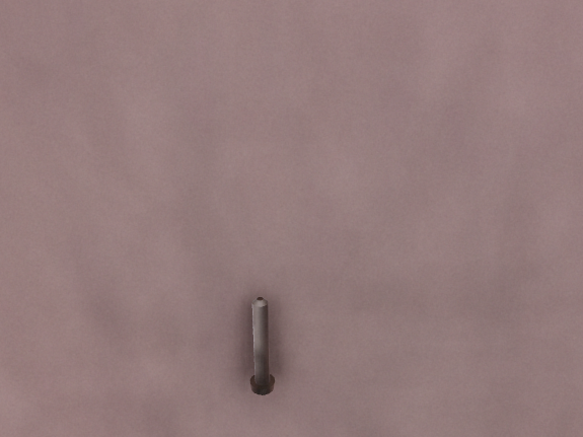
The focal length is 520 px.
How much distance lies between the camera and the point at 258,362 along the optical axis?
0.128 metres

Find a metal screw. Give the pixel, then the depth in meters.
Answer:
(263, 380), 0.130 meters

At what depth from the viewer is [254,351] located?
12.7cm

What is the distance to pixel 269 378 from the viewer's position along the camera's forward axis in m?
0.131

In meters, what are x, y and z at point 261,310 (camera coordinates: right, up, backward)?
(-0.007, -0.022, -0.122)

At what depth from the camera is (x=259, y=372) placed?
129 mm

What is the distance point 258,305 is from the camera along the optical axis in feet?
0.399

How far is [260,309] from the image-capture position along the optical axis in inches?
4.80

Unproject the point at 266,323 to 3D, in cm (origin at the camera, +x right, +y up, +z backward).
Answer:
(-0.6, -2.5, -12.4)

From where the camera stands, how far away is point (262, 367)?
0.128m

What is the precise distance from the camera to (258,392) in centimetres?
13.0
